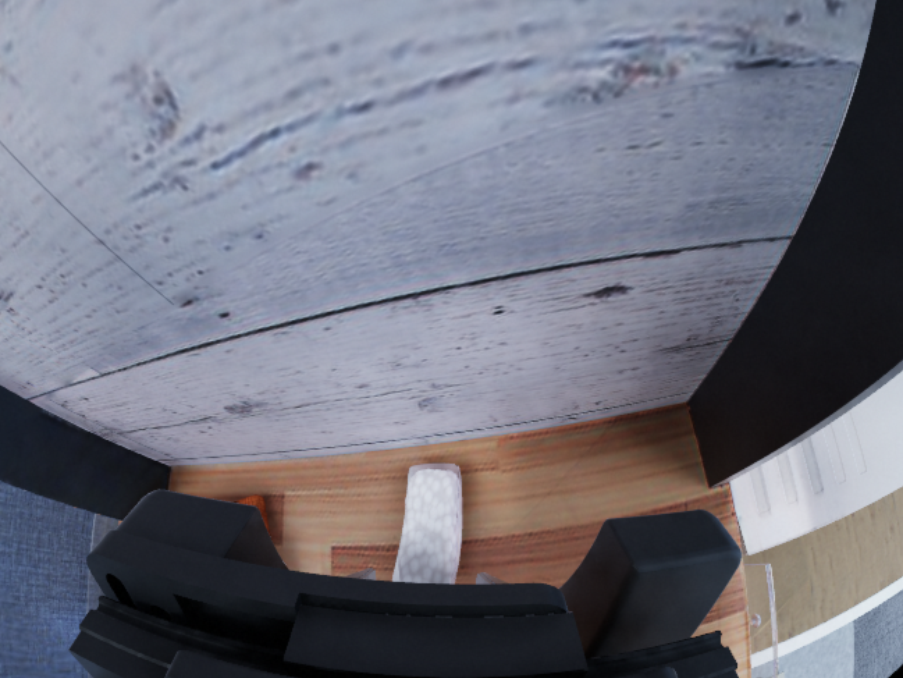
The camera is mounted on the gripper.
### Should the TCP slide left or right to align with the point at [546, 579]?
right

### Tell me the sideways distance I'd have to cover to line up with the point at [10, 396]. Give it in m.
0.217 m to the left

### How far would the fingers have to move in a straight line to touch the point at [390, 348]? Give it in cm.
about 9.3 cm

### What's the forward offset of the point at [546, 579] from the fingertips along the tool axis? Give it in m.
about 0.013 m

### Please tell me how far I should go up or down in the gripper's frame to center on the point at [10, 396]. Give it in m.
0.067 m up

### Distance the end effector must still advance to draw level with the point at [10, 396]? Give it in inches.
about 0.3 in

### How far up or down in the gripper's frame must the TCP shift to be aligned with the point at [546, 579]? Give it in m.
0.018 m down

